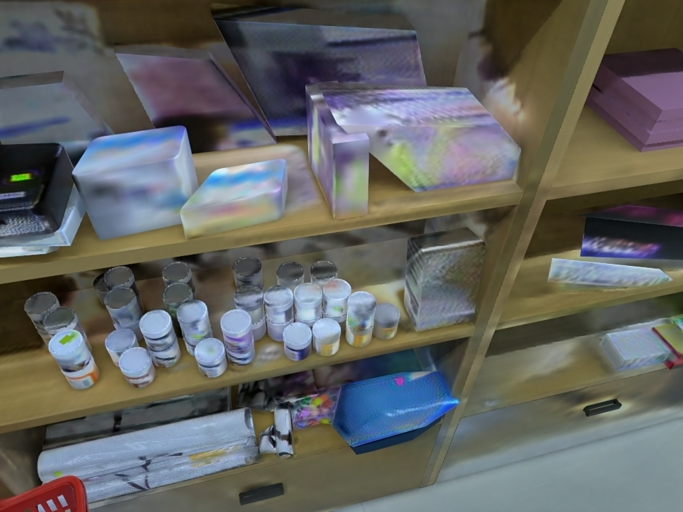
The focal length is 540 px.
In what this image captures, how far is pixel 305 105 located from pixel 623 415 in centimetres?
144.1

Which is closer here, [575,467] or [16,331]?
[16,331]

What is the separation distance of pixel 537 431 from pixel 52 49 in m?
1.51

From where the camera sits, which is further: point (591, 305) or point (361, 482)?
point (361, 482)

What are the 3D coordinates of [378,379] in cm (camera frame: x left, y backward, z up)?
(-8.9, -128.3, -29.6)

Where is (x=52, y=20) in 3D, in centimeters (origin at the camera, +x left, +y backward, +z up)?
(40.7, -75.4, 33.2)

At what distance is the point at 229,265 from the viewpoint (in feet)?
3.85

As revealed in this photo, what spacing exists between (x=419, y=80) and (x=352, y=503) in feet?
4.08

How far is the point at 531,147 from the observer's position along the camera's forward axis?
2.599 ft

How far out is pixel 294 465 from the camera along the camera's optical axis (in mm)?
1299

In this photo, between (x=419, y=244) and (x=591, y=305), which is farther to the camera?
(x=591, y=305)

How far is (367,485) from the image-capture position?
4.972 feet

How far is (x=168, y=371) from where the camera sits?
98.2cm

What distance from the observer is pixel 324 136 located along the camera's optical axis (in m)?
0.74

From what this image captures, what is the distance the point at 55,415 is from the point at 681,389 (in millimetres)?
1710

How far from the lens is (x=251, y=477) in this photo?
128.5 centimetres

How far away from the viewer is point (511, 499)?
1634 mm
